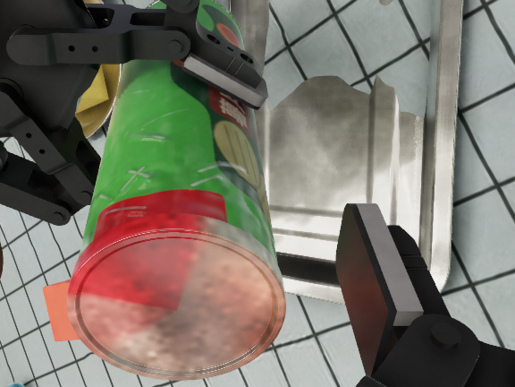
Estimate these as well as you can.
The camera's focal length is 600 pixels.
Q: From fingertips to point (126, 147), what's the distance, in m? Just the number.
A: 0.07
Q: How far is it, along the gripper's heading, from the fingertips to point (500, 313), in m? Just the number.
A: 0.12
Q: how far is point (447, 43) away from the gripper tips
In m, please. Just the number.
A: 0.25
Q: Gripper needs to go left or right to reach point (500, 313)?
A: right
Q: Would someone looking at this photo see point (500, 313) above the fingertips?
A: no
